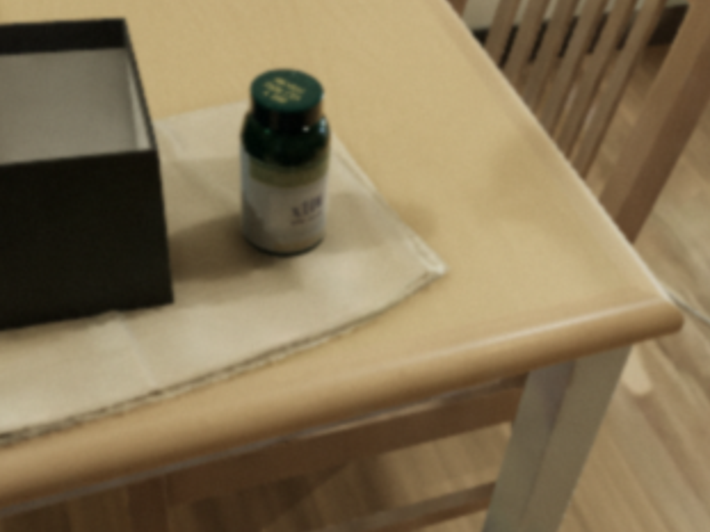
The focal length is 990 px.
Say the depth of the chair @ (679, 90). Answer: Around 30.9 inches
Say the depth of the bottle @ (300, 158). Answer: Around 21.4 inches
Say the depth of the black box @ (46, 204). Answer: Around 19.5 inches
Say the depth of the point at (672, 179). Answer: Around 76.4 inches
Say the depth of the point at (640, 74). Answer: Around 87.0 inches
